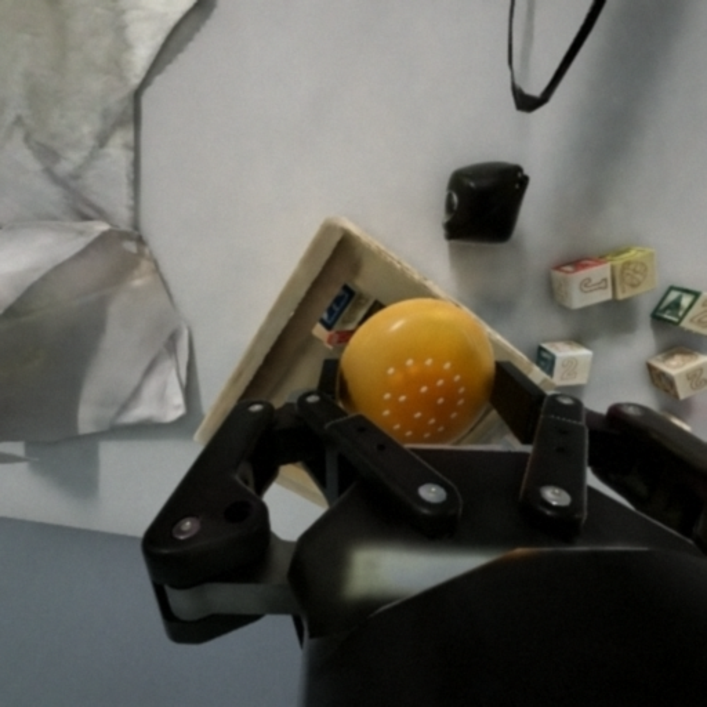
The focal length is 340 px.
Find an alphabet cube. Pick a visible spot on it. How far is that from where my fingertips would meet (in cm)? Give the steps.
Where the fingertips would meet: pixel (412, 373), depth ≈ 17.2 cm
Alphabet cube: pixel (633, 274), depth ≈ 26.1 cm
Ahead = object depth - fingertip depth = 26.1 - 17.2 = 8.9 cm
Right of the fingertips ≈ 18.5 cm
Down from the fingertips ≈ -7.1 cm
Straight-line distance = √(ahead² + right² + down²) = √(8.9² + 18.5² + (-7.1)²) = 21.7 cm
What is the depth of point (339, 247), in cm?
16.2
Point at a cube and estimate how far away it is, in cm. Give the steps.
Location: (558, 355)
Edges: (564, 342), (564, 385)
Size in the image = 385 - 342 = 43 px
Physical size ≈ 3.8 cm
Depth = focal length × physical size / size in the image = 340 × 3.8 / 43 = 30.0 cm
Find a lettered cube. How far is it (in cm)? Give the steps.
Location: (673, 380)
Edges: (671, 351), (690, 396)
Size in the image = √((690 - 671)² + (396 - 351)²) = 49 px
Physical size ≈ 4.2 cm
Depth = focal length × physical size / size in the image = 340 × 4.2 / 49 = 29.1 cm
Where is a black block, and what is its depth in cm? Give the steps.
Location: (499, 192)
Edges: (444, 199), (521, 206)
Size in the image = √((521 - 444)² + (206 - 199)²) = 77 px
Physical size ≈ 5.1 cm
Depth = focal length × physical size / size in the image = 340 × 5.1 / 77 = 22.5 cm
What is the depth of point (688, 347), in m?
0.315
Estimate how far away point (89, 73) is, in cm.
24.3
